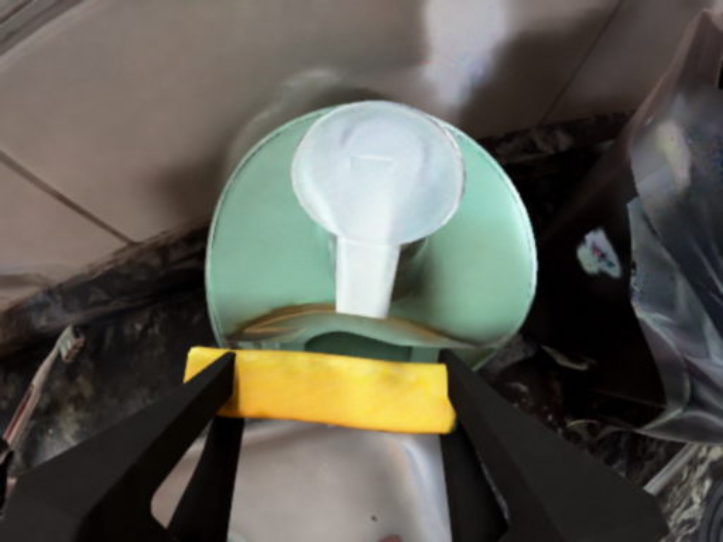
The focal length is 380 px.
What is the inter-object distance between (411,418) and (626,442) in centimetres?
28.1

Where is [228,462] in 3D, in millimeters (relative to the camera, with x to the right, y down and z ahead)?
(-37, 52, 89)

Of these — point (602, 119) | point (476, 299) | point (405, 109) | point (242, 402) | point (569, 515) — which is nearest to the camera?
point (569, 515)

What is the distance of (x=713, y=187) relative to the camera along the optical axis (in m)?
0.068

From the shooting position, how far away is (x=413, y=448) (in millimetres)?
318

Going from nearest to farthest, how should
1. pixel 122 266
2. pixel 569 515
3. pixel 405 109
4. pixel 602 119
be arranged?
pixel 569 515 → pixel 405 109 → pixel 122 266 → pixel 602 119

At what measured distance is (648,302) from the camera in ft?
0.340

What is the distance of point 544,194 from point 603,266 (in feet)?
0.617

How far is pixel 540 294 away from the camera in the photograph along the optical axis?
197 mm

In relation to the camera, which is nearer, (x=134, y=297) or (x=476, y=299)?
(x=476, y=299)

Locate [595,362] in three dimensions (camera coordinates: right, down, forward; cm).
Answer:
(14.5, 5.6, 19.7)

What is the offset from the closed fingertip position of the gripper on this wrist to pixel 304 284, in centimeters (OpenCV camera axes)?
(-1.4, -2.4, 1.8)

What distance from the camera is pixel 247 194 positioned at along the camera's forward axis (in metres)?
0.124

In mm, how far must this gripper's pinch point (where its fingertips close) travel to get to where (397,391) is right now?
23

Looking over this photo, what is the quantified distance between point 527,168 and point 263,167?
8.56 inches

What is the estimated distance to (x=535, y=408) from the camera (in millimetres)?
250

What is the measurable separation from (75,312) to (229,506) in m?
0.214

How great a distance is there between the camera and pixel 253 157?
0.400 ft

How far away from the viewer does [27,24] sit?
0.207 feet

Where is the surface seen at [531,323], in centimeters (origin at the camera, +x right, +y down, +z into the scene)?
(11.8, 3.7, 24.1)

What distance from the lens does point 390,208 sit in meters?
0.067

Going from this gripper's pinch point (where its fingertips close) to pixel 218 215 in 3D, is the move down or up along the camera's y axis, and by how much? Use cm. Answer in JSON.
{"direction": "up", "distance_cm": 4.8}

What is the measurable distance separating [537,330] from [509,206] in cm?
15.8

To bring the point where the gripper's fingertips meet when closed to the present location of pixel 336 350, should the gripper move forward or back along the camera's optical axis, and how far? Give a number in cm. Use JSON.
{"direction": "forward", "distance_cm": 13.8}

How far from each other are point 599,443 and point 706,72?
0.899ft

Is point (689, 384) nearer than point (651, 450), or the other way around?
point (689, 384)

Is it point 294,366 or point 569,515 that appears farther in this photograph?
point 294,366
